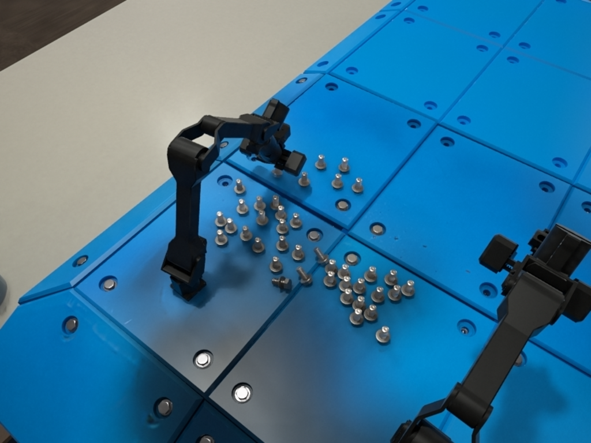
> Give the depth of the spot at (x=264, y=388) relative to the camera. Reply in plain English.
I'd say 1027 millimetres.
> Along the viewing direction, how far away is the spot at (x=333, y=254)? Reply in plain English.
Roughly 1239 millimetres from the viewpoint.
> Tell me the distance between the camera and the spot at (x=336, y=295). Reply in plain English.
The depth is 1167 millimetres.
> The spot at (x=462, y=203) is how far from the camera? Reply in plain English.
Close to 1347 millimetres.
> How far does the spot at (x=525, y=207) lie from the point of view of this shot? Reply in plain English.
The depth is 1341 millimetres.
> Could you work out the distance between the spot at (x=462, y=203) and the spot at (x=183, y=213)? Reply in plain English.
approx 787 millimetres
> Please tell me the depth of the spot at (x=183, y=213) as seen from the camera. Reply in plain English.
1001 millimetres or so.
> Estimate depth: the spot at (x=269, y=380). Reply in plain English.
Its depth is about 1038 millimetres.
